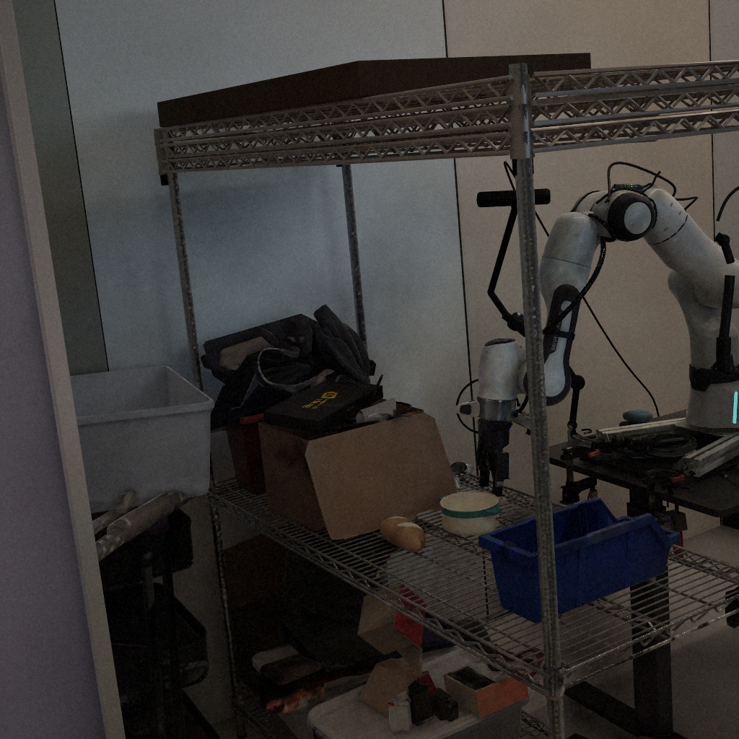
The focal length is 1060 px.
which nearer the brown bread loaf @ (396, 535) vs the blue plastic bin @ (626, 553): the blue plastic bin
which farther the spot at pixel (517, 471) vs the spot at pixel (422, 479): the spot at pixel (517, 471)
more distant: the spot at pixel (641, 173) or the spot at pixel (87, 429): the spot at pixel (641, 173)
